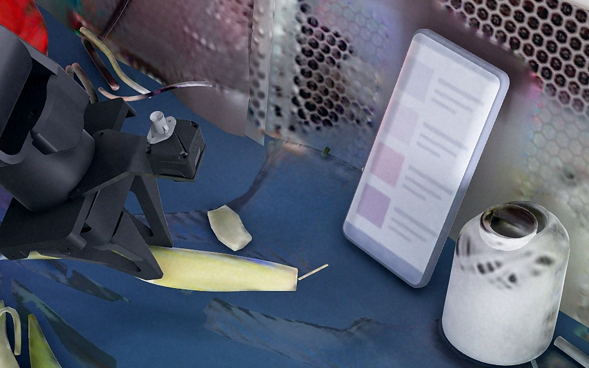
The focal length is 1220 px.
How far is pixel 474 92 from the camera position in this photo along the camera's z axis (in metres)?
0.78

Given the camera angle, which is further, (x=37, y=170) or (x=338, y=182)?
(x=338, y=182)

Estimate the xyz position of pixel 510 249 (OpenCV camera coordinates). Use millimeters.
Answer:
(132, 40, 743)

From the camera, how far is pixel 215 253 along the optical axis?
0.78 metres

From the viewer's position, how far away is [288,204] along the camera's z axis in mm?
912

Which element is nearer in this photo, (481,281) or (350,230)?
(481,281)

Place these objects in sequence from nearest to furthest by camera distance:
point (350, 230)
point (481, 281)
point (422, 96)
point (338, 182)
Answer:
point (481, 281), point (422, 96), point (350, 230), point (338, 182)

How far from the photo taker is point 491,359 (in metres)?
0.78

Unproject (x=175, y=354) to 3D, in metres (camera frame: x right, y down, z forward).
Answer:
(-0.077, 0.110, 0.786)

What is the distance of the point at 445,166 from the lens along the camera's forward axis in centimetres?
80.5

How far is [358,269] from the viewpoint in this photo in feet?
2.81

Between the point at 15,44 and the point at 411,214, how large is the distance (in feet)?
0.98

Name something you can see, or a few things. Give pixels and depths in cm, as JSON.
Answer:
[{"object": "grey rod", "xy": [579, 359], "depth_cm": 78.2}, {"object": "husk flake", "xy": [228, 232], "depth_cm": 87.5}, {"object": "white rounded container", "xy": [487, 291], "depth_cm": 75.3}, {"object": "upright phone", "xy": [443, 126], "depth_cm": 80.4}, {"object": "dark thin rod", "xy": [88, 45], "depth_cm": 106.0}, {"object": "yellow husk", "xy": [252, 275], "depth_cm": 76.7}]

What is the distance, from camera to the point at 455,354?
0.79 m

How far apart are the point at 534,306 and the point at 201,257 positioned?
212mm

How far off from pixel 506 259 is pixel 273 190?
9.34 inches

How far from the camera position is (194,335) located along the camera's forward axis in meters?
0.80

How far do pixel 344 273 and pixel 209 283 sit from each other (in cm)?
12.2
